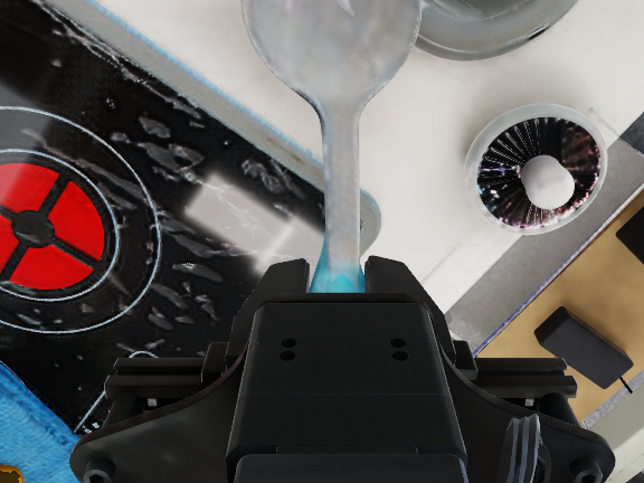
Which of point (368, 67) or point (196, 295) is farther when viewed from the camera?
point (196, 295)

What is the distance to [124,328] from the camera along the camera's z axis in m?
0.250

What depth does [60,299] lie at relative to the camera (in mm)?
244

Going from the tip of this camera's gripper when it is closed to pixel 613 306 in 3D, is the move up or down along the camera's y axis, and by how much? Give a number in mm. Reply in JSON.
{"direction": "down", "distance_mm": 81}

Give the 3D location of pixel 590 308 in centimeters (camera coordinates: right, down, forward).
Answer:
(38.9, 9.6, 90.0)

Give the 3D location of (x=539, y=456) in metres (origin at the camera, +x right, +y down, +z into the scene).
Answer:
(0.030, 0.030, 0.086)

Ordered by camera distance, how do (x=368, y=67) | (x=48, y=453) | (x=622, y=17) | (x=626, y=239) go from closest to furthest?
(x=368, y=67), (x=622, y=17), (x=48, y=453), (x=626, y=239)

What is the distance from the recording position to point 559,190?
0.612 feet

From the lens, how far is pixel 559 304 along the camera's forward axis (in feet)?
2.944

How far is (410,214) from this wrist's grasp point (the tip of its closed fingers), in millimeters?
66

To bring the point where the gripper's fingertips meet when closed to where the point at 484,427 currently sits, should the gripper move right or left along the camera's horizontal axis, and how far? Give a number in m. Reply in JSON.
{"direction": "right", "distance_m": 0.025}

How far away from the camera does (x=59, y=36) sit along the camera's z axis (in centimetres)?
20.1

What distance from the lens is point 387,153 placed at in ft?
0.731

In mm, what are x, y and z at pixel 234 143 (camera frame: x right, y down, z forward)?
(-30, -34, 217)

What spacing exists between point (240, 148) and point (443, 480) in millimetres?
166

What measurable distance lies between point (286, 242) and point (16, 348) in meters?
0.120

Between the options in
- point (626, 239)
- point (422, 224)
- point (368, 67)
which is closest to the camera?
point (368, 67)

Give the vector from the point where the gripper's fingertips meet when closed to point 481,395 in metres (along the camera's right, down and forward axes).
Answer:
(0.023, 0.014, -0.068)

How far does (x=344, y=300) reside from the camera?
10.2 cm

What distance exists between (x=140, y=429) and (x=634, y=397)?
0.829 ft

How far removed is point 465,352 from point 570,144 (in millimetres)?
97

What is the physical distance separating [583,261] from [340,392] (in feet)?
2.837

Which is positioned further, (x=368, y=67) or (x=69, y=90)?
(x=69, y=90)

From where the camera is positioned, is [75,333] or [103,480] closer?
[103,480]

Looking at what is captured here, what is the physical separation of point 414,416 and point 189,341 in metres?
0.189

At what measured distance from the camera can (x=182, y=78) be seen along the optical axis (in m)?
0.207

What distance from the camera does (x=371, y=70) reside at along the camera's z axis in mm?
148
